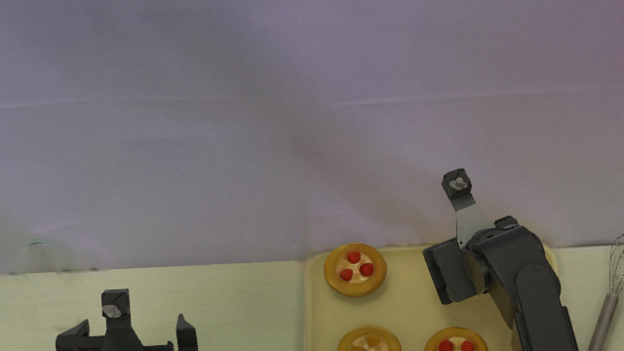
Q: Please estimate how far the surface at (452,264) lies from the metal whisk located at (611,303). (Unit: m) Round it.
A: 0.2 m
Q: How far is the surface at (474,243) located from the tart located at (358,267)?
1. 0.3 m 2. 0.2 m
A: 2. 0.2 m
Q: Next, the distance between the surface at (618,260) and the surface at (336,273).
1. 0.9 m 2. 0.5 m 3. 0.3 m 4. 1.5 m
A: 3. 0.3 m
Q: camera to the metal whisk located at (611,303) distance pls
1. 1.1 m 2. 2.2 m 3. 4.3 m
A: 2. 2.2 m
